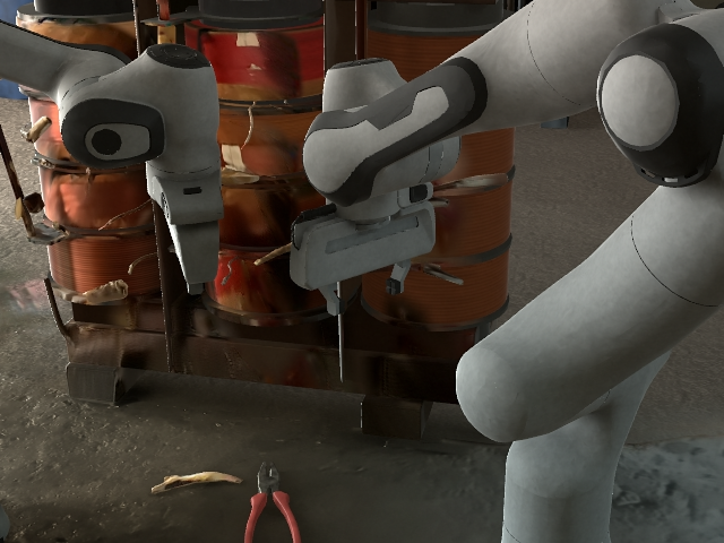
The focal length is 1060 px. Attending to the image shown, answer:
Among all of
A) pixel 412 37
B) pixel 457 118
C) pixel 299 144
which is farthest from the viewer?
pixel 299 144

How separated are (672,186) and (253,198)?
30.83 inches

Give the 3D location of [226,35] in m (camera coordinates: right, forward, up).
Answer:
(-0.182, 1.419, 0.317)

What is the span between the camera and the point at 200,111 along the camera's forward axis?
118.3cm

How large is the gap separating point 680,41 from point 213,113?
59.5cm

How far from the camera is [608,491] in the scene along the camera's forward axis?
3.496 feet

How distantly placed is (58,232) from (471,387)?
33.89 inches

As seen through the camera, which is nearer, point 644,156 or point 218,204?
point 644,156

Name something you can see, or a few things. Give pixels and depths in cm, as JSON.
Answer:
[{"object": "red handled pliers", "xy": [272, 481], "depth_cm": 144.4}, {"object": "long thin curved scrap", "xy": [175, 481], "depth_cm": 145.5}]

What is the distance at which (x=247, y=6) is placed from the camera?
141.4 cm

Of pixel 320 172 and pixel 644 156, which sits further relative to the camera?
pixel 320 172

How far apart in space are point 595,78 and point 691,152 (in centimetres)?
14.6

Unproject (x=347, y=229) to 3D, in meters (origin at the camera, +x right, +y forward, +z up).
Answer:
(-0.016, 1.225, 0.049)

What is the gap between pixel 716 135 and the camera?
769 mm

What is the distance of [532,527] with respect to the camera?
107.0 cm

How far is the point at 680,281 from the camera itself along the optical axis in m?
0.853

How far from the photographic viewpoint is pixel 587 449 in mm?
1054

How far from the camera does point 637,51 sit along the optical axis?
30.24 inches
